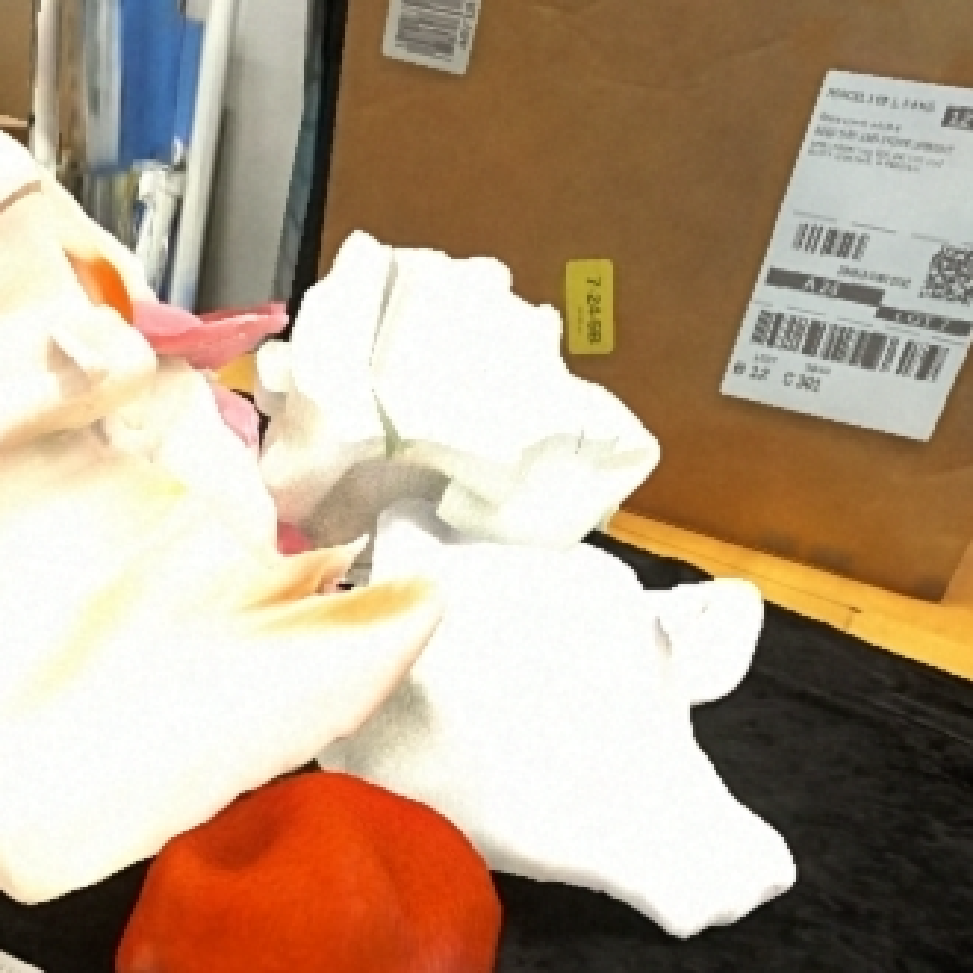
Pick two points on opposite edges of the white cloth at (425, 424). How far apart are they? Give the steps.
Real size ≈ 13.4 cm
Edge pixels: (297, 318), (573, 548)
Apparent size = √((573 − 297)² + (548 − 318)²) = 359 px
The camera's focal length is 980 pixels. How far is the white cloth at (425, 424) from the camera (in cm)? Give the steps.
Depth = focal length × real size ÷ apparent size = 980 × 13.4 ÷ 359 = 36.6 cm
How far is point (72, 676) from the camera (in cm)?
25.0
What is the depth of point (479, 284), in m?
0.365
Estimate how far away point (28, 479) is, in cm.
29.2
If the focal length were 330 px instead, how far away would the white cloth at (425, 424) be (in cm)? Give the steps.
Depth = focal length × real size ÷ apparent size = 330 × 13.4 ÷ 359 = 12.3 cm
